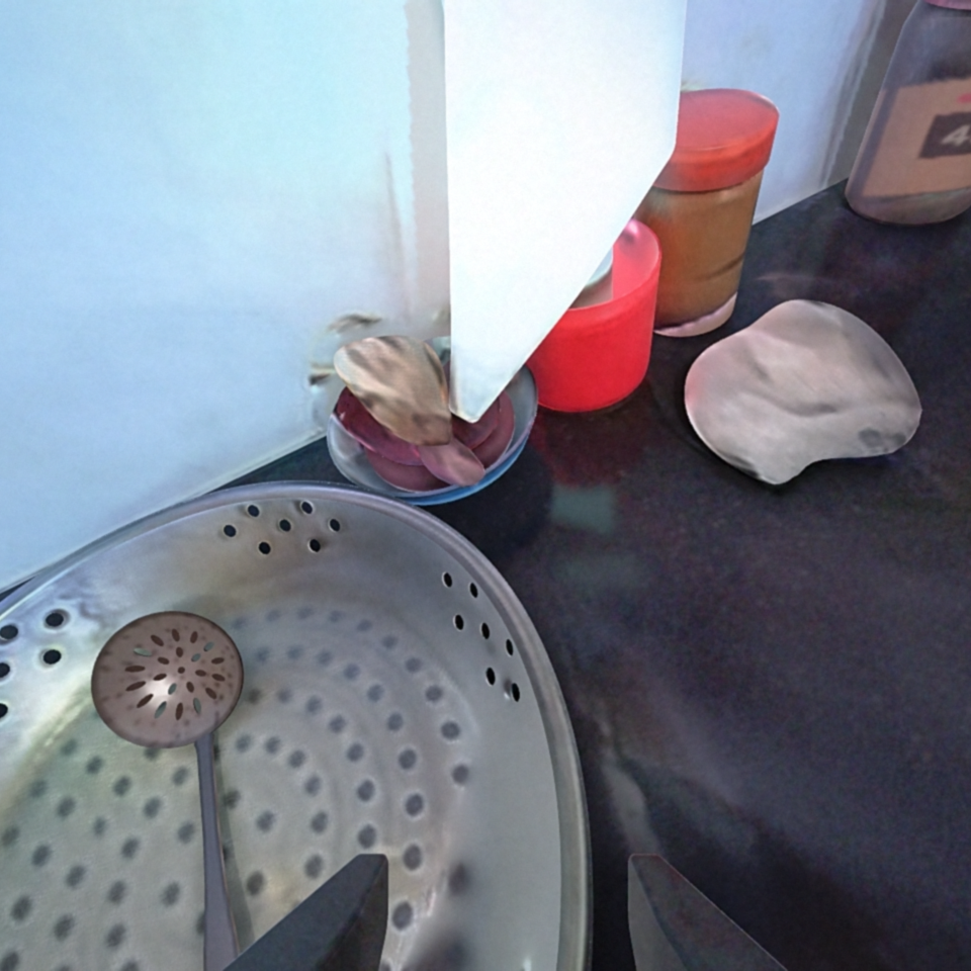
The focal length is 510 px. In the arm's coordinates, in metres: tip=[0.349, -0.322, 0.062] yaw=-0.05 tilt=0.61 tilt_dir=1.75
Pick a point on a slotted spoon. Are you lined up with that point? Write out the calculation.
Slotted spoon: at (167, 630)
Going straight down, the gripper lands at: (565, 867)
Error right in the picture ≈ -0.183 m
Error up in the picture ≈ 0.087 m
Picture right, in the arm's axes = (cos(yaw), sin(yaw)) = (cos(-0.05), sin(-0.05)) = (0.999, -0.050)
Picture up, in the arm's axes = (-sin(yaw), cos(yaw)) = (0.050, 0.999)
Move = error right × picture right + error up × picture up = -0.183 × (0.999, -0.050) + 0.087 × (0.050, 0.999) = (-0.178, 0.096) m
Target = tip + move = (0.349, -0.322) + (-0.178, 0.096) = (0.171, -0.226) m
Distance to move = √((-0.178)² + 0.096²) = 0.202 m
Lined up (within 0.02 m)? 0.202 ≥ 0.02, so no
